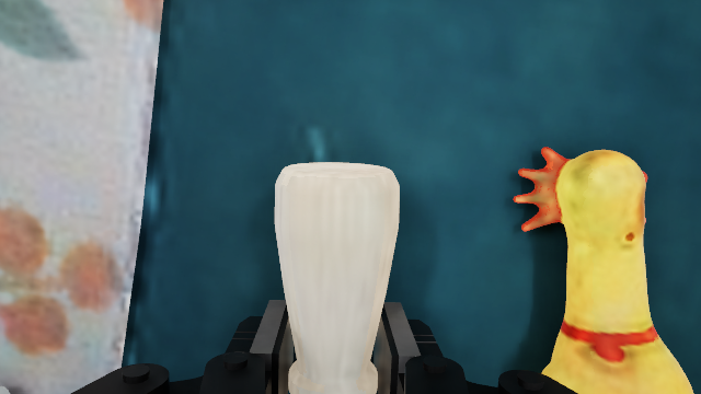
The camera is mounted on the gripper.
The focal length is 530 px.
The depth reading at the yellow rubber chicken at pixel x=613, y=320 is 5.6 inches.
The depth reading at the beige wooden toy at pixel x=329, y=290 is 4.8 inches.
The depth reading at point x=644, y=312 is 5.6 inches.
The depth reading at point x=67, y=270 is 6.2 inches.
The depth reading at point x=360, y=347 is 5.1 inches.
